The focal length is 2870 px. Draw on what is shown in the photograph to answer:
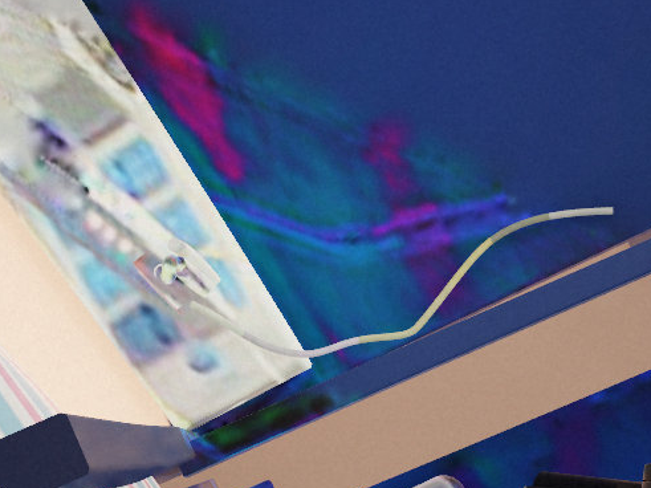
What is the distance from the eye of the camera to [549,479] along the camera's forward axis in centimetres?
146.8

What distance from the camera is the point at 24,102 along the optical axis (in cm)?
166.7

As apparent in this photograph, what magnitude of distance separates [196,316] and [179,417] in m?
0.059

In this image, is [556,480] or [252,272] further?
[252,272]

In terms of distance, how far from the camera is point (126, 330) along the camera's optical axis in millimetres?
1651

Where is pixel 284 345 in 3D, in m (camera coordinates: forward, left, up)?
(1.645, 0.024, -0.058)

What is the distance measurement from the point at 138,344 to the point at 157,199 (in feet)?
0.277

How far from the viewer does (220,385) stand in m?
1.645

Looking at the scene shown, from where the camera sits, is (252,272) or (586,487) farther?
(252,272)

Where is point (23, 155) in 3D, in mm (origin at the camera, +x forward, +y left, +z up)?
(1663, 175, 51)

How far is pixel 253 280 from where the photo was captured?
5.415 ft

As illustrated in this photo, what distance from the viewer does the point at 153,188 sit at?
5.444ft

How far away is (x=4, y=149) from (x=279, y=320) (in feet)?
0.617

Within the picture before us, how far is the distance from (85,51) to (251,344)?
0.647ft

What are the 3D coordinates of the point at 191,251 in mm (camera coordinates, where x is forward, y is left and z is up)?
(1609, 75, -4)

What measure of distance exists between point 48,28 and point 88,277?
148 millimetres

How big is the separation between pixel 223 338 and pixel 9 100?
0.614 ft

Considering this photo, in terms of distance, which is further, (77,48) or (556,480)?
(77,48)

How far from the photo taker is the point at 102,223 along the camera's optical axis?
65.26 inches

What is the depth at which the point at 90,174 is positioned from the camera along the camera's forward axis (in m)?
1.661

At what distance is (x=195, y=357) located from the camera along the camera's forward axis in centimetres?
164.8
